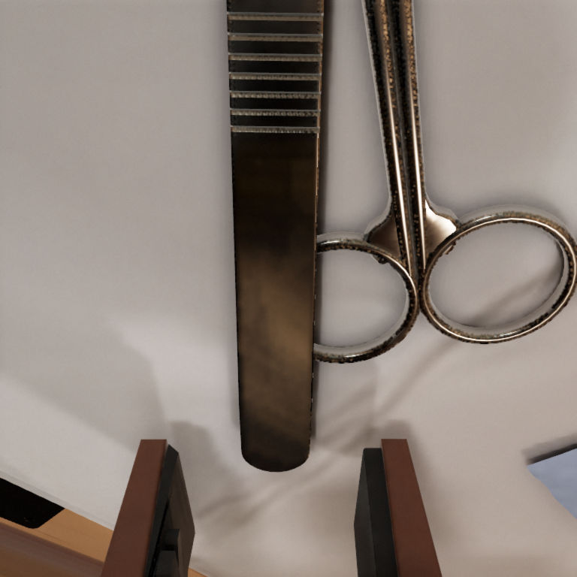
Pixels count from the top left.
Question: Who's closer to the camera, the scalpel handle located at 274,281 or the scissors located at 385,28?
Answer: the scissors

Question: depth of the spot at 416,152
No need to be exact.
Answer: 8 cm

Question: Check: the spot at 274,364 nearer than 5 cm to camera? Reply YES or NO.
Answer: NO

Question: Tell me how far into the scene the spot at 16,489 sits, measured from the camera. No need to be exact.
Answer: 79 cm

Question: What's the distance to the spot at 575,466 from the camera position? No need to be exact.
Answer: 13 cm

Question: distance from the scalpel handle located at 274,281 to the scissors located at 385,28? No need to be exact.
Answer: 4 cm

